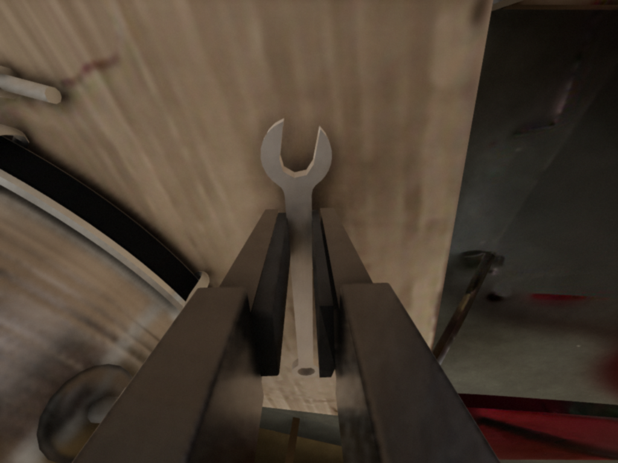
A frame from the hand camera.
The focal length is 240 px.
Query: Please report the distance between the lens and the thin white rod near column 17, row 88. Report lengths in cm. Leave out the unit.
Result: 7.2
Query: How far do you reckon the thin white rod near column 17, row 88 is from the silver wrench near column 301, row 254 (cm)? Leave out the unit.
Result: 9.8
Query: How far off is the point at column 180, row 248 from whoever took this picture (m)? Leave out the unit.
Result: 0.111
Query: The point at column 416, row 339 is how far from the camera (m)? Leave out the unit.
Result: 0.024
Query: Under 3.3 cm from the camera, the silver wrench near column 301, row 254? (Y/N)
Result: N
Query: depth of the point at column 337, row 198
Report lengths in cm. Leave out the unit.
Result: 8.4
